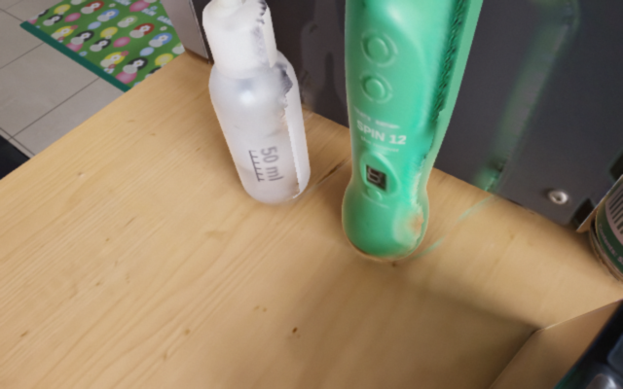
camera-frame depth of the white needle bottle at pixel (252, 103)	6.1 in.
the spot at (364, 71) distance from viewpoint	4.3 in.
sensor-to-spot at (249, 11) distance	5.4 in.
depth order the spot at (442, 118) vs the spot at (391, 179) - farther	The spot at (391, 179).
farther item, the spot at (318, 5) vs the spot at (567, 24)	The spot at (318, 5).
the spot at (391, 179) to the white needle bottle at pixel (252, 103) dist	2.3 in.
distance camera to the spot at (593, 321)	4.5 in.
